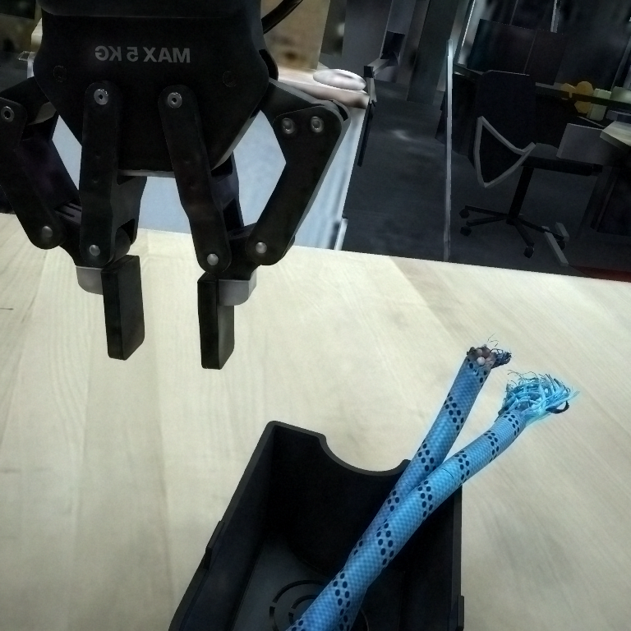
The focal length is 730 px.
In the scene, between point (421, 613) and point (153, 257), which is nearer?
point (421, 613)

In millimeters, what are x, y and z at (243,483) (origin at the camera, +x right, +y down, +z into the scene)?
(-30, 70, 306)

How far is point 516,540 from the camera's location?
0.403 metres

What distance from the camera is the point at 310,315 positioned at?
2.006ft

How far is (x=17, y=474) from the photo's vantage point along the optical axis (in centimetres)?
37.0

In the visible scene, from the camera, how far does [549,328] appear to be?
0.693 metres

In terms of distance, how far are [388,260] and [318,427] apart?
1.126 ft

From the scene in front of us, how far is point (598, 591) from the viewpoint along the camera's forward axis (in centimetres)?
37.9

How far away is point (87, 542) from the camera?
1.111ft

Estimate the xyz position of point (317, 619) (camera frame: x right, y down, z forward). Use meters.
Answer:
(0.001, 0.118, 0.284)

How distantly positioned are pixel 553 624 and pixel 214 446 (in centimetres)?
20.1

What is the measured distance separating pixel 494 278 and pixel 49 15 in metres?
0.617

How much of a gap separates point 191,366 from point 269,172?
1.462 meters

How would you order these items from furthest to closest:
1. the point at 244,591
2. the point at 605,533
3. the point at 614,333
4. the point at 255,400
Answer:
the point at 614,333 → the point at 255,400 → the point at 605,533 → the point at 244,591

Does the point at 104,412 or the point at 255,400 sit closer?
the point at 104,412

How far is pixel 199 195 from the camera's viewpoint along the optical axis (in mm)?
252

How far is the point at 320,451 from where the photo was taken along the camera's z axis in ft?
1.123
